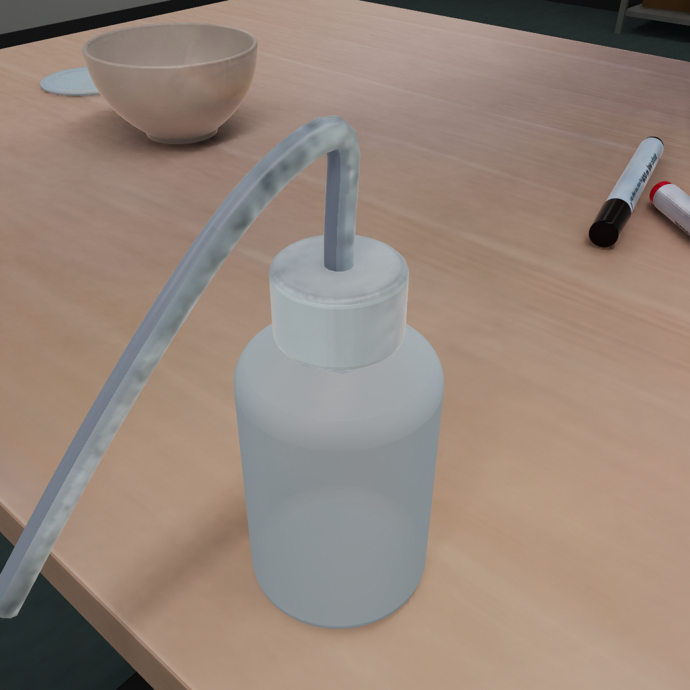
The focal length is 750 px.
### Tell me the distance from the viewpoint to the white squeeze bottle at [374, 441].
Around 6.7 inches

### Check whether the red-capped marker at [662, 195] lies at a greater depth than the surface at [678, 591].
Yes

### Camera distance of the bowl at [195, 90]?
Around 18.6 inches

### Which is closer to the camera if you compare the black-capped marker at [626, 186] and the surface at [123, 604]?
The surface at [123, 604]

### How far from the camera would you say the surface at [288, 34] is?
Around 30.5 inches

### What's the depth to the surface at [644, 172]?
Around 17.7 inches

